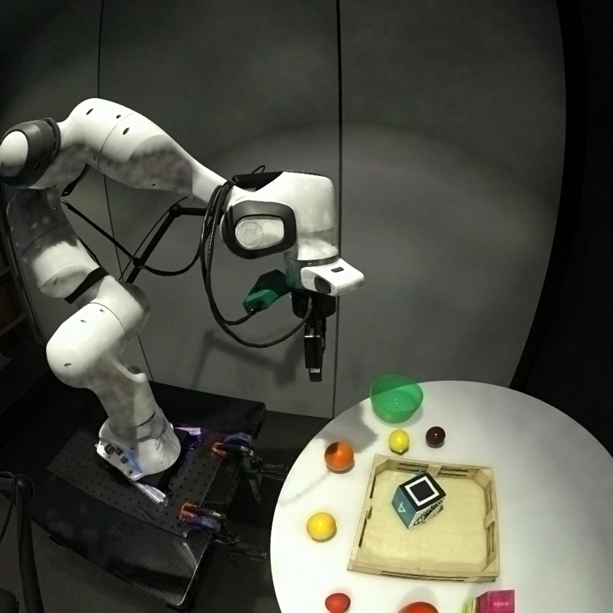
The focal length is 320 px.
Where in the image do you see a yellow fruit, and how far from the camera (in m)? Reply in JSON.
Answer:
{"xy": [322, 529], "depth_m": 0.518}

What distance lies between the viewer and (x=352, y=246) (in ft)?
4.319

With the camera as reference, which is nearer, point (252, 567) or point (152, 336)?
point (252, 567)

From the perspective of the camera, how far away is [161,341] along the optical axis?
1782mm

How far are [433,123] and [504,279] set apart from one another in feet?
2.430

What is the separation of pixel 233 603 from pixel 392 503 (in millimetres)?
909

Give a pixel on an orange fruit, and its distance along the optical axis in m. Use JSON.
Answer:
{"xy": [337, 452], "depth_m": 0.678}

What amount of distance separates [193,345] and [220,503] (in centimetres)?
126.2

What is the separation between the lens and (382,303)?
1408 mm

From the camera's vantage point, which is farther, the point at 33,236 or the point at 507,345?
the point at 507,345

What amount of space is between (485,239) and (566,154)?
0.566 m

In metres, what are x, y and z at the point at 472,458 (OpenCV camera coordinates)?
(0.436, 0.398, 0.693)

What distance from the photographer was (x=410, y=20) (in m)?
0.832

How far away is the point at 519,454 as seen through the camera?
26.47 inches

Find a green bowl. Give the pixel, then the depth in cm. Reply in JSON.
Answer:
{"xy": [399, 407], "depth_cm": 88.3}

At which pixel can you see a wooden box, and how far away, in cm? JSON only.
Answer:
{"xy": [448, 548], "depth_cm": 48.4}

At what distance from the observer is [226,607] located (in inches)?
32.47

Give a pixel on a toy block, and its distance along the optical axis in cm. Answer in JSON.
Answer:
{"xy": [415, 495], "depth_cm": 54.5}

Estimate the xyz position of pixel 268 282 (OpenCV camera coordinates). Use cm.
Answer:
(-6.2, -3.9, 51.4)

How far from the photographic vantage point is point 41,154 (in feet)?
1.000

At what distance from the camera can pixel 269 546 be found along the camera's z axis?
110.3cm

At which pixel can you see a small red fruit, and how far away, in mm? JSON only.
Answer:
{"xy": [337, 601], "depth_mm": 385}

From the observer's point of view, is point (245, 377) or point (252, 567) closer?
point (252, 567)
